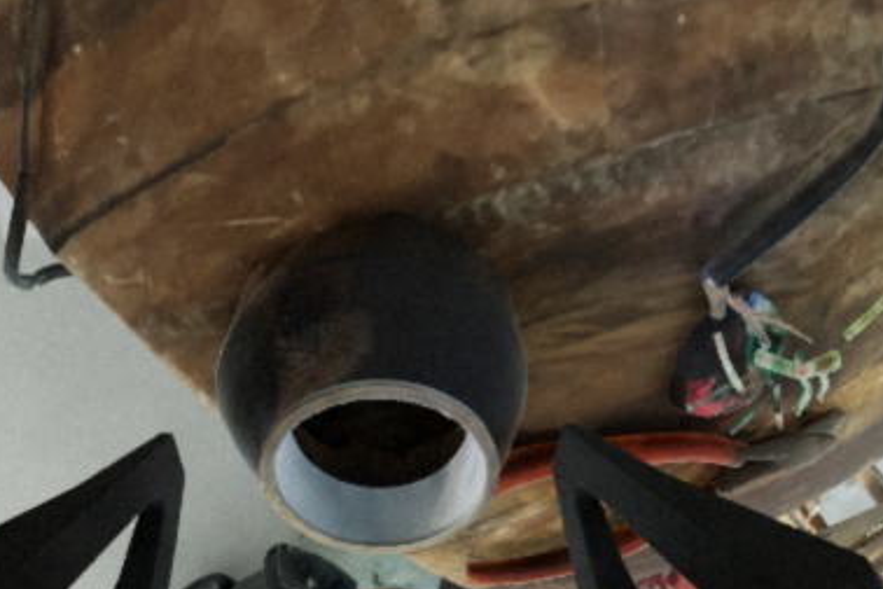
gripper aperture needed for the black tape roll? 6.9 centimetres
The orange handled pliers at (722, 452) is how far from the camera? 16.3 centimetres
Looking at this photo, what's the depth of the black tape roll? 10.4 centimetres
